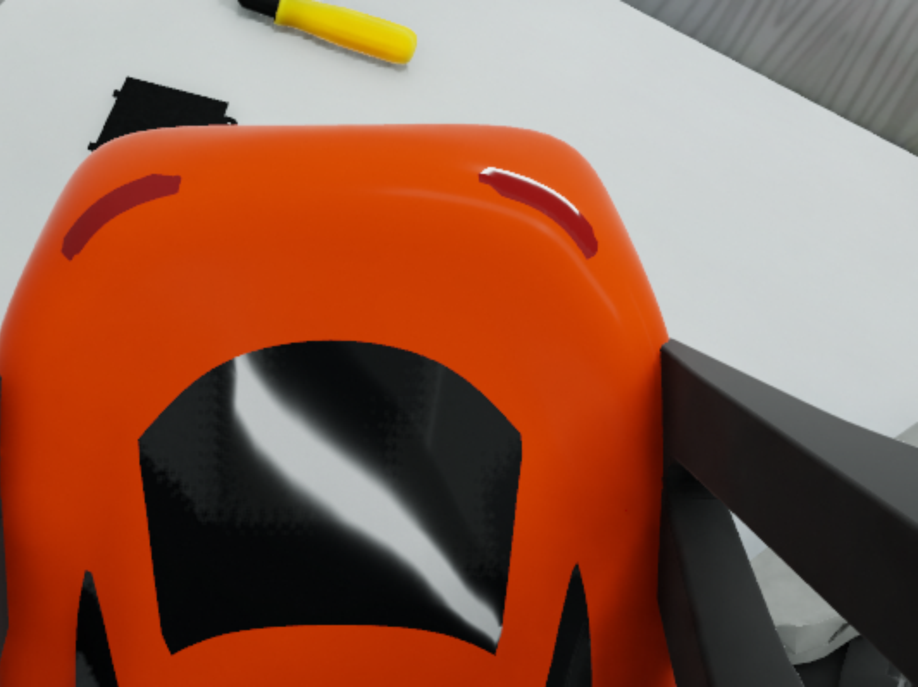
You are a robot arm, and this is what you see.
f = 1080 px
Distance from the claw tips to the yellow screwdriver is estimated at 44.3 centimeters.
